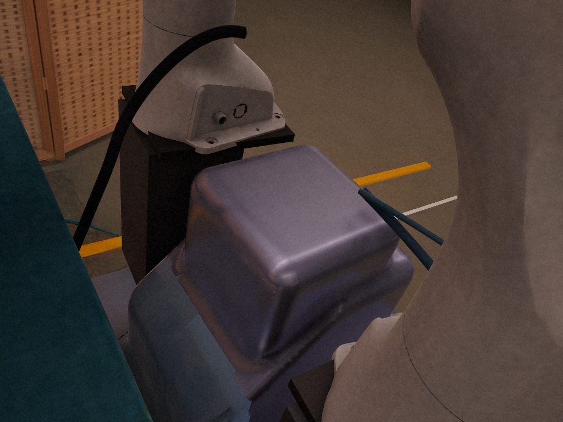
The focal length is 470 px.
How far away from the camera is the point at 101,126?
5.579ft

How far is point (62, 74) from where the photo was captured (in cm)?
144.4

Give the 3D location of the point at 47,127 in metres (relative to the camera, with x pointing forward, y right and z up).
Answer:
(1.513, -0.761, 0.273)

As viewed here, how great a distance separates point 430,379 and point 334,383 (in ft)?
0.485

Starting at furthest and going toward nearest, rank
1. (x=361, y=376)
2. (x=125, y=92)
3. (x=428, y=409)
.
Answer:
1. (x=125, y=92)
2. (x=361, y=376)
3. (x=428, y=409)

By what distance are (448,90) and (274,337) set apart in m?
0.388

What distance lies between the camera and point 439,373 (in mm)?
248

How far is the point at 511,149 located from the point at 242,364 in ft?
1.512

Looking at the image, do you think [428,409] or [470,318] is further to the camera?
[428,409]

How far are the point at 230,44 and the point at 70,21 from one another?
3.378 ft

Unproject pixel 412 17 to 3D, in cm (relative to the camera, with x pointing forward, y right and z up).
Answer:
(19.6, 5.5, 8.1)

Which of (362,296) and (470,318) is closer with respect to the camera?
(470,318)

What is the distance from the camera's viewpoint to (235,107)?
0.631m

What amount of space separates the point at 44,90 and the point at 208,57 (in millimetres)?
1092

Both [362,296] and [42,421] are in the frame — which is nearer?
[42,421]

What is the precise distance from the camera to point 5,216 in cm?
47.3

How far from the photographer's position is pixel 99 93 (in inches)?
63.45

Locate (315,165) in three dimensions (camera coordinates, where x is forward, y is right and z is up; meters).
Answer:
(0.604, 0.045, 0.060)

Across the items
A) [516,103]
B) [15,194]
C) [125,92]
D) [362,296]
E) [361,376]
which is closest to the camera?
[516,103]

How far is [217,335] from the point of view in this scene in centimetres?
59.2

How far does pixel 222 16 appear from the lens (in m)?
0.543

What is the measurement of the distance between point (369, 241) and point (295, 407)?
0.209 meters

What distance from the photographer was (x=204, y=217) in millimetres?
544
